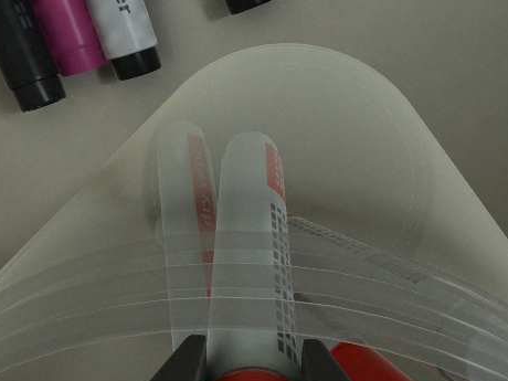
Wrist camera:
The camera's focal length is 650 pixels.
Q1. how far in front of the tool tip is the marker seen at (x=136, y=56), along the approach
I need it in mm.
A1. Close to 110mm.

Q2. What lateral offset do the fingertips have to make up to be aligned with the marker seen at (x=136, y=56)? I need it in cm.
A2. Best guess: 4cm to the left.

